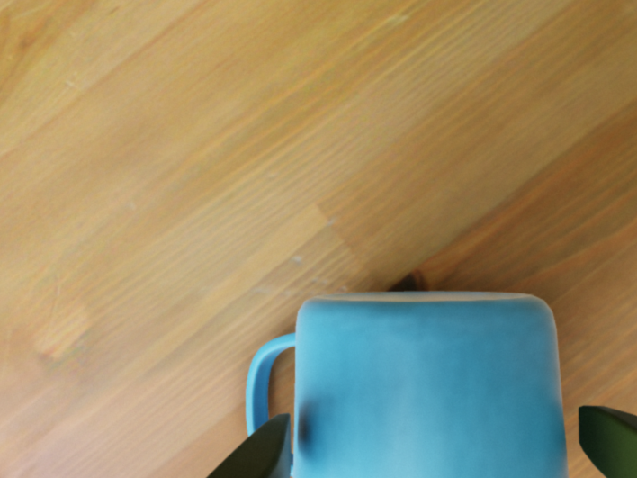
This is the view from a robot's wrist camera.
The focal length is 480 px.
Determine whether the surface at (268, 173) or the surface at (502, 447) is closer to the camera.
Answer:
the surface at (502, 447)
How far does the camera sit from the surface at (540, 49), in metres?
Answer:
0.196 m
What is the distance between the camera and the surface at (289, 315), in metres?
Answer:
0.197 m
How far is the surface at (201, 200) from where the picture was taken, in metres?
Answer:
0.197 m
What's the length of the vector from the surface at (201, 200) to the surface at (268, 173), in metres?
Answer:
0.030 m
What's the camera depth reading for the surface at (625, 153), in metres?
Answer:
0.196 m
